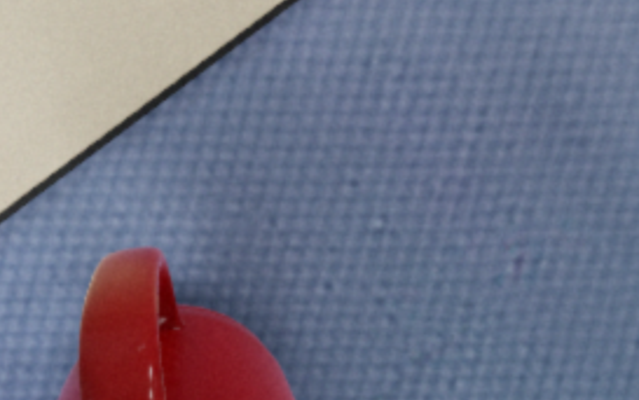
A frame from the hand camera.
Query: Report the depth value at point (225, 120). (Unit: cm) Use a full sentence.
Result: Looking through the camera, point (225, 120) is about 16.7 cm away.
Query: Report the depth value at point (251, 143). (Unit: cm) Use a full sentence.
Result: Looking through the camera, point (251, 143) is about 16.8 cm away.
Query: Report the depth value at point (558, 33). (Unit: cm) Use a full sentence.
Result: Looking through the camera, point (558, 33) is about 18.6 cm away.
Query: Report the depth value at point (429, 64). (Unit: cm) Use a full sentence.
Result: Looking through the camera, point (429, 64) is about 17.8 cm away.
Query: Report the depth value at point (232, 251). (Unit: cm) Use a full sentence.
Result: Looking through the camera, point (232, 251) is about 16.8 cm away.
Query: Report the depth value at point (57, 265). (Unit: cm) Use a full sentence.
Result: Looking through the camera, point (57, 265) is about 15.7 cm away.
Query: So how far away from us is point (101, 19) in this picture? (Unit: cm) Use a full sentence.
Result: The estimated depth of point (101, 19) from the camera is 15.4 cm.
